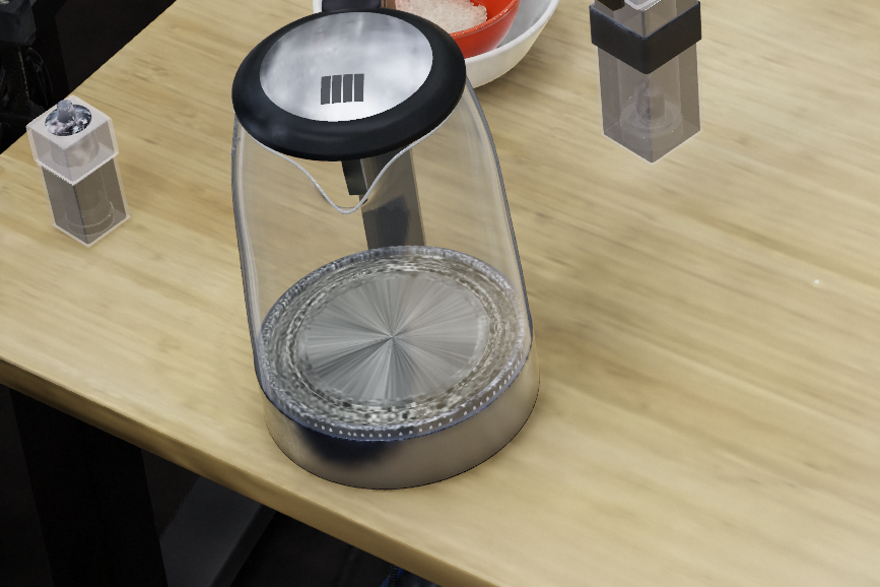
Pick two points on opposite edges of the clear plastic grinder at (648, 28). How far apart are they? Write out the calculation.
Physical size ≈ 6.3 cm
Edges: (590, 33), (701, 25)
Size in pixels = sqrt((701 - 590)^2 + (33 - 25)^2) = 111 px
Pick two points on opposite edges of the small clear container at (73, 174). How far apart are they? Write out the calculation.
Physical size ≈ 5.0 cm
Edges: (40, 181), (118, 161)
Size in pixels = sqrt((118 - 40)^2 + (181 - 161)^2) = 81 px
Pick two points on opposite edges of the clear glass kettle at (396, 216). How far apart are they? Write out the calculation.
Physical size ≈ 14.6 cm
Edges: (238, 248), (506, 195)
Size in pixels = sqrt((506 - 238)^2 + (248 - 195)^2) = 273 px
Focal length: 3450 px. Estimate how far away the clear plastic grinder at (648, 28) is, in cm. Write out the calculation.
Distance from the camera = focal length * physical size / size in pixels = 3450 * 6.3 / 111 = 195.8 cm
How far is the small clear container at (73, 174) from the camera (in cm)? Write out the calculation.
Distance from the camera = focal length * physical size / size in pixels = 3450 * 5.0 / 81 = 213.0 cm
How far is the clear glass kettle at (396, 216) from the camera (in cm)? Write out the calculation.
Distance from the camera = focal length * physical size / size in pixels = 3450 * 14.6 / 273 = 184.5 cm
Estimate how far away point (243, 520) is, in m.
2.902
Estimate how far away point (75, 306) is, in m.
2.040
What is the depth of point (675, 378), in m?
1.943
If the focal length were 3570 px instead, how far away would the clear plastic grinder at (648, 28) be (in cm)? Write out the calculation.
Distance from the camera = focal length * physical size / size in pixels = 3570 * 6.3 / 111 = 202.6 cm
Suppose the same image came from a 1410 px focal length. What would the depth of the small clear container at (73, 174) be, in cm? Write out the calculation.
Distance from the camera = focal length * physical size / size in pixels = 1410 * 5.0 / 81 = 87.0 cm
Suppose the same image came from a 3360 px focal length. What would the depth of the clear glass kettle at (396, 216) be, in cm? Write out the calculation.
Distance from the camera = focal length * physical size / size in pixels = 3360 * 14.6 / 273 = 179.7 cm
